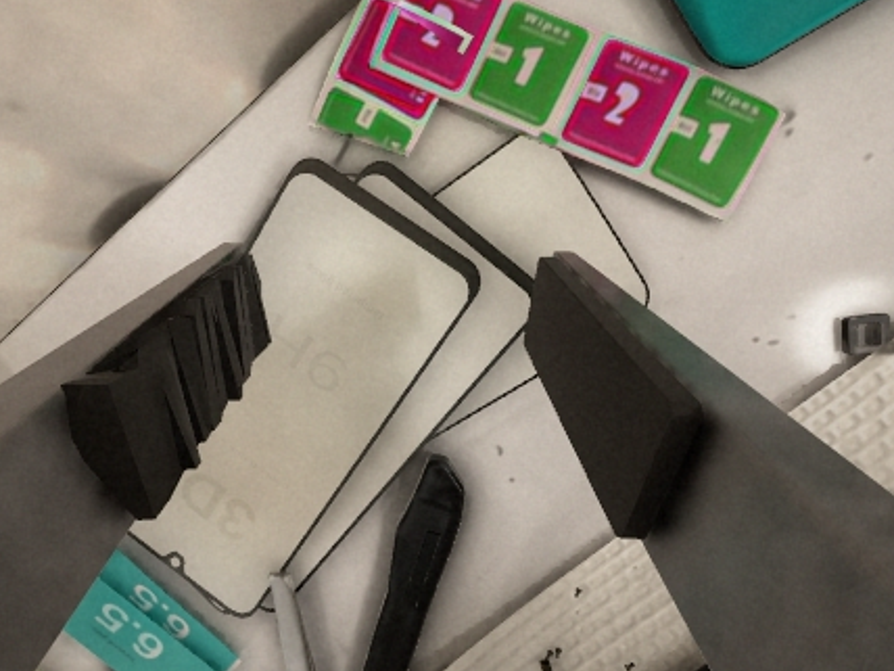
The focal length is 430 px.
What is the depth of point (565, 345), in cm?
6.6
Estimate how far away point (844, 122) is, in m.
0.119
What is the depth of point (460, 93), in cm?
13.1
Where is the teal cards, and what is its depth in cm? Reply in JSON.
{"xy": [124, 634], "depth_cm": 17.0}
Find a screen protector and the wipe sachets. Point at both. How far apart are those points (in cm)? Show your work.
Screen protector: pixel (489, 312), depth ≈ 13.3 cm
Wipe sachets: pixel (372, 99), depth ≈ 13.6 cm
Difference across the image ≈ 7.7 cm
Depth difference = 13.6 - 13.3 = 0.3 cm
Distance = √(difference across the image² + depth difference²) = √(7.7² + 0.3²) = 7.7 cm
